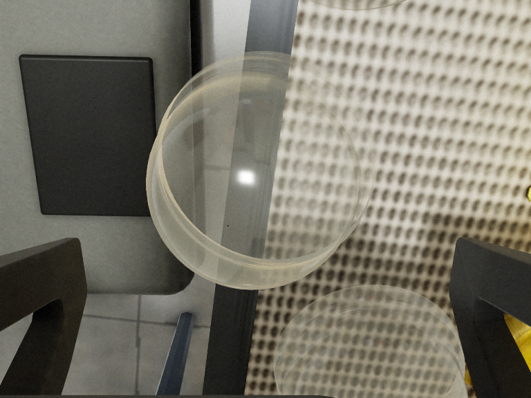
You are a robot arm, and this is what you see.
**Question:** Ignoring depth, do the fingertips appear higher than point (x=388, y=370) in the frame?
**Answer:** Yes

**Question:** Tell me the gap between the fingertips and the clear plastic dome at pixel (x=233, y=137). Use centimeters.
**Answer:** About 3.5 cm

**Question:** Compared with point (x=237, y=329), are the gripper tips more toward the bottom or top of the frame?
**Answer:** Top

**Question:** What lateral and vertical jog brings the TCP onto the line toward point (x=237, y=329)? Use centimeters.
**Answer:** Left: 1.1 cm, down: 7.1 cm

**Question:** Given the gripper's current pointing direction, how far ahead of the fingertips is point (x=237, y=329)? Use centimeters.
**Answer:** About 6.9 cm

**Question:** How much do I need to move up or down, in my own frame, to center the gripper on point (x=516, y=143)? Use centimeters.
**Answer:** Up: 0.2 cm

